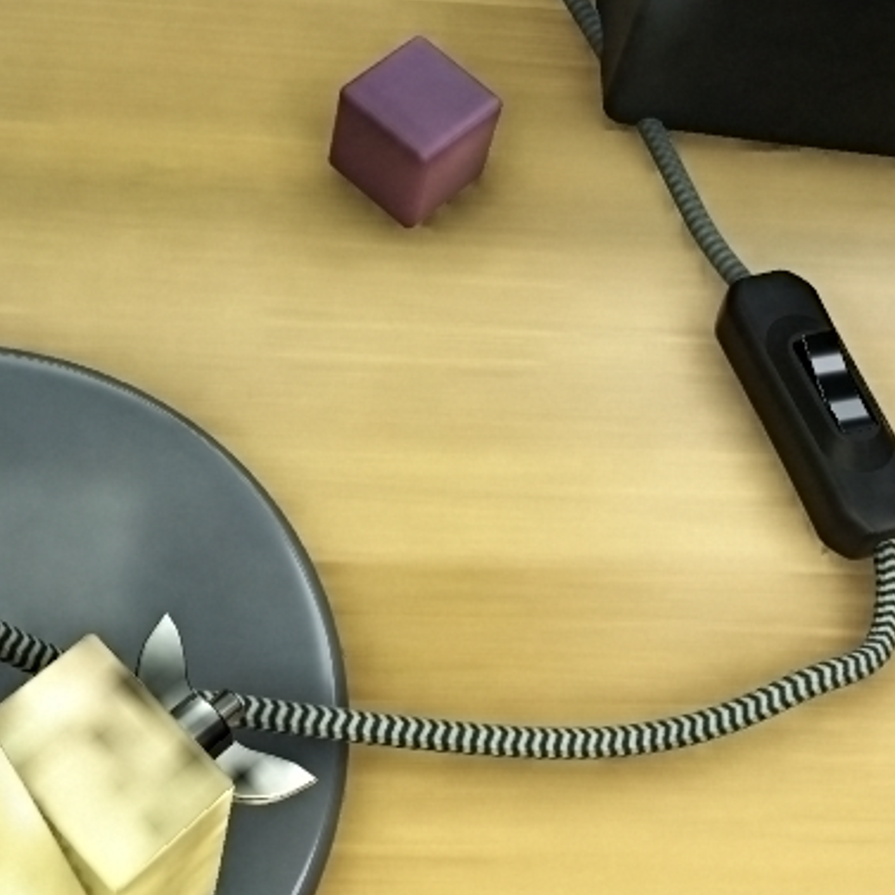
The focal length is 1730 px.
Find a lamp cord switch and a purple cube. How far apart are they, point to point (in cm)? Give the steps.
Lamp cord switch: at (834, 445), depth ≈ 33.8 cm
Purple cube: at (400, 134), depth ≈ 35.5 cm
Offset in the image plane ≈ 10.6 cm
Depth offset = 35.5 - 33.8 = 1.7 cm
Straight-line distance = sqrt(offset in the image plane^2 + depth offset^2) = sqrt(10.6^2 + 1.7^2) = 10.7 cm
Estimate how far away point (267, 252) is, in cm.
36.6
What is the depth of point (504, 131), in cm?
39.4
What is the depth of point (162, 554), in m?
0.314
